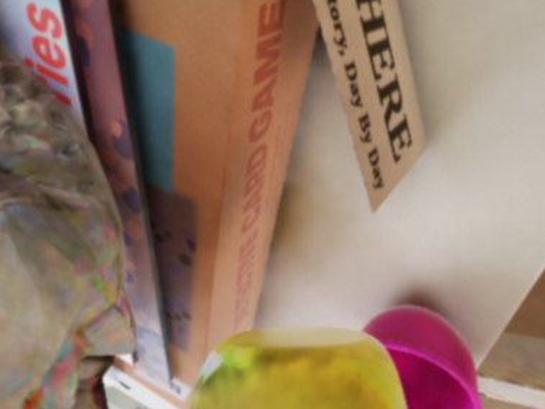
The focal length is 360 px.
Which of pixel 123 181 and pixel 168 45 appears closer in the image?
pixel 168 45

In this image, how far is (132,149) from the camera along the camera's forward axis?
123mm

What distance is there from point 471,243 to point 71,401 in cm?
15.2

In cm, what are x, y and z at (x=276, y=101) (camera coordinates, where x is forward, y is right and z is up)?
(12.3, 0.2, 3.6)

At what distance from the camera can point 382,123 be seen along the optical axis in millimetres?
102

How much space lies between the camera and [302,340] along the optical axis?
0.295 ft

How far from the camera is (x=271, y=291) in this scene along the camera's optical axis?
0.22 meters

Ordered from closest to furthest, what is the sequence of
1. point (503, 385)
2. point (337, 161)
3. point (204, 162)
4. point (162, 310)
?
point (204, 162) < point (337, 161) < point (162, 310) < point (503, 385)

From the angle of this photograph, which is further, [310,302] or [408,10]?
[310,302]

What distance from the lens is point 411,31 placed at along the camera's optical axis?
0.11 m

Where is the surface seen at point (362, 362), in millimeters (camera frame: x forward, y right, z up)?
(80, 20, -34)

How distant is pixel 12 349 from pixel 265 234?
4.08 inches

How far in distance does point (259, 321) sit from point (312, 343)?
0.535ft

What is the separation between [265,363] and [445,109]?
0.10 metres

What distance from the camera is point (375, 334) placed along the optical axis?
0.504ft

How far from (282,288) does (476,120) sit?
0.463 feet

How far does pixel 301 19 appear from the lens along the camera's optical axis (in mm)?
110

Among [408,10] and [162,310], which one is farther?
[162,310]

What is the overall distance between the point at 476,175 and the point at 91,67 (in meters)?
0.13

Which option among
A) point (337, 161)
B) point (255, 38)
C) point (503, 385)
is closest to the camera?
point (255, 38)

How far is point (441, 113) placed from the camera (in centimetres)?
12.0

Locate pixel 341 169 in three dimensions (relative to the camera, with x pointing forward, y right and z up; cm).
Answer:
(15.3, 3.1, 1.6)

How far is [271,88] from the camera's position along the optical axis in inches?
4.49
